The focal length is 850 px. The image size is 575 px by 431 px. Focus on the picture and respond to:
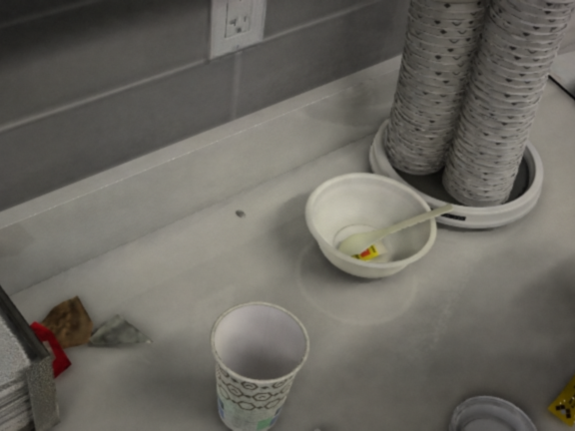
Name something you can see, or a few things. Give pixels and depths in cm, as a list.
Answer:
- empty patterned paper cup (252, 372): 86.1 cm
- yellow packet (566, 407): 88.5 cm
- brown crumpled scrap (72, 316): 89.4 cm

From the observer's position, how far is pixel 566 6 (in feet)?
2.895

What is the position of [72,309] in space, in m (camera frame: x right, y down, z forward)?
(-0.225, 0.099, 0.898)

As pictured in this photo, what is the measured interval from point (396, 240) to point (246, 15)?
0.329 metres

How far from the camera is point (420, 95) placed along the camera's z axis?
997 mm

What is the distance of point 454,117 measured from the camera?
40.16 inches

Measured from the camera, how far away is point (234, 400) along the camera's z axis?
78.2cm

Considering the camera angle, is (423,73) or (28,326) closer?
(28,326)

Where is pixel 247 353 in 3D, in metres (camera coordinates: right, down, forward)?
(-0.040, 0.136, 0.842)

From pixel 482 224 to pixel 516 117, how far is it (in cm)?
14.9

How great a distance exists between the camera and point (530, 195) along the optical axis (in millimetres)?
1076

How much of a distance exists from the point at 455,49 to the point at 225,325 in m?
0.412

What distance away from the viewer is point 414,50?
0.975 m

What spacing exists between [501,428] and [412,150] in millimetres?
365

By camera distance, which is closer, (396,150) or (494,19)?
(494,19)

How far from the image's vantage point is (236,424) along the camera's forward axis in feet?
2.679

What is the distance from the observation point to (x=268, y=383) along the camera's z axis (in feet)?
2.425

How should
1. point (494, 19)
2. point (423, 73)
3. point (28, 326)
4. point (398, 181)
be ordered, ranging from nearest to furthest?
1. point (28, 326)
2. point (494, 19)
3. point (423, 73)
4. point (398, 181)
